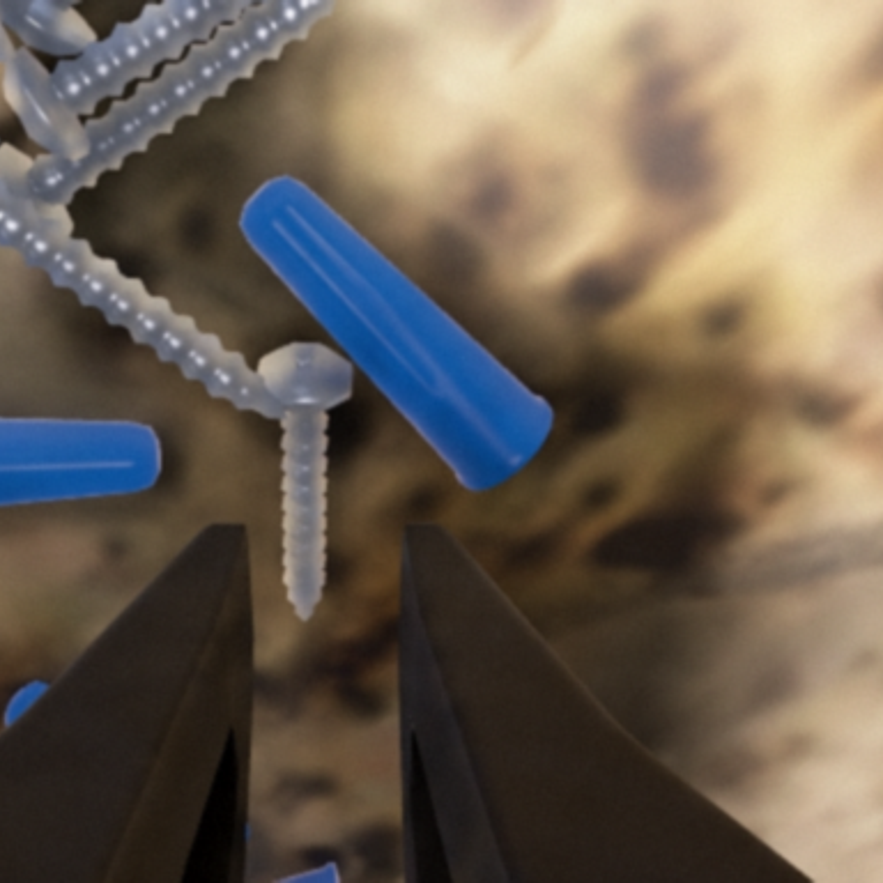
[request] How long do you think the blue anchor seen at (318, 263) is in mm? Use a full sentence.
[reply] The longest side of the blue anchor seen at (318, 263) is approximately 29 mm.
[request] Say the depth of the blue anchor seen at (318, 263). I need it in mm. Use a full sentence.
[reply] Looking through the camera, the blue anchor seen at (318, 263) is about 80 mm away.
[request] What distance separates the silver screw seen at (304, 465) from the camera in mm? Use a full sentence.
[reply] The silver screw seen at (304, 465) sits 91 mm from the camera.
